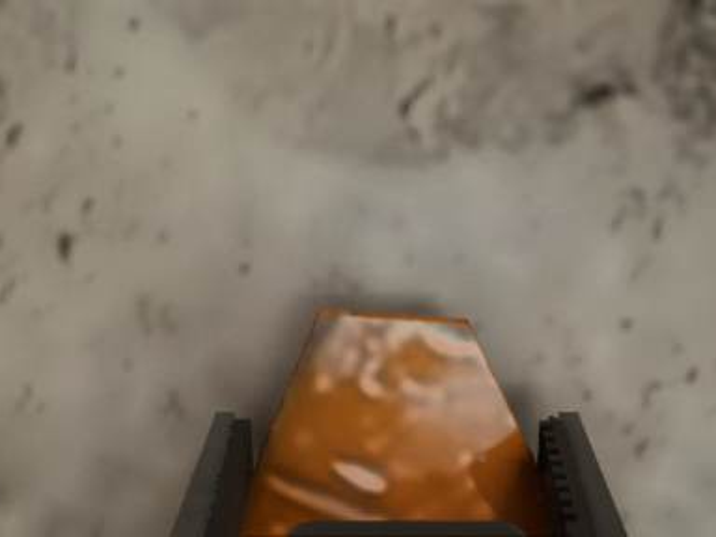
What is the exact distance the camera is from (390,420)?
0.681 feet

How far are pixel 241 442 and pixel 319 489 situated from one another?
19 mm

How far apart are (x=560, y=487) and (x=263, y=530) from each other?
5.8 cm

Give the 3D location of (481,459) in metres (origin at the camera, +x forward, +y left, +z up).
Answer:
(0.208, -0.023, -0.035)

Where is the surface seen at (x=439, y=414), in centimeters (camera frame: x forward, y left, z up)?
(20.7, -1.5, -2.7)

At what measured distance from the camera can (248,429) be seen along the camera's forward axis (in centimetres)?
20.7

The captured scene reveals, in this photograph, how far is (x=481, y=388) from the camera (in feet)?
0.677

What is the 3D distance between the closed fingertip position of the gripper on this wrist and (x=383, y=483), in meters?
0.008

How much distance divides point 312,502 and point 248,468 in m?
0.014

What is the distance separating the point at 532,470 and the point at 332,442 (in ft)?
0.122

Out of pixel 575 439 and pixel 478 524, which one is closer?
pixel 478 524

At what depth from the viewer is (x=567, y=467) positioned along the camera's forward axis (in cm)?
19.2

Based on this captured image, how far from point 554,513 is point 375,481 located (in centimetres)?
3.6

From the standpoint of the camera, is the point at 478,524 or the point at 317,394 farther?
the point at 317,394

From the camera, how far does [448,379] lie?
0.206m

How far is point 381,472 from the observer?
0.209m

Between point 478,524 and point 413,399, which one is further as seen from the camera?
point 413,399

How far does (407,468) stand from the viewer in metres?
0.209

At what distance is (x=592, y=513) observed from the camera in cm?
17.9

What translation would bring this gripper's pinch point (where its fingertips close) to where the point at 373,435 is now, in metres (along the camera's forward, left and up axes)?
(-0.004, 0.004, 0.002)

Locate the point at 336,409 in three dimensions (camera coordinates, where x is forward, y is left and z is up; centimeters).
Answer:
(20.8, 0.4, -2.6)

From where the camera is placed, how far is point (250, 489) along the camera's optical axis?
210mm

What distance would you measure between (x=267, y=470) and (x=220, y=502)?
26mm

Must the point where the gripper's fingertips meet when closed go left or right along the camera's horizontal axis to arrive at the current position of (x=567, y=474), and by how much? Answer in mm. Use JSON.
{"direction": "right", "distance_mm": 28}
